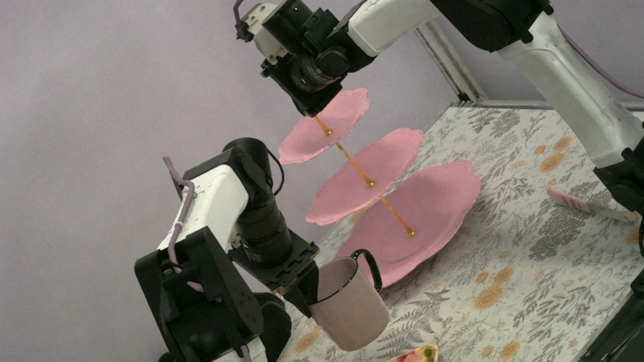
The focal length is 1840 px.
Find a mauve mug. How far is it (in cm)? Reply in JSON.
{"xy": [355, 320], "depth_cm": 230.3}
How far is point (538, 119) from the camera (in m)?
2.727
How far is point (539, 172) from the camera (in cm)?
259.5
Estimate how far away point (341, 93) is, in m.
2.594
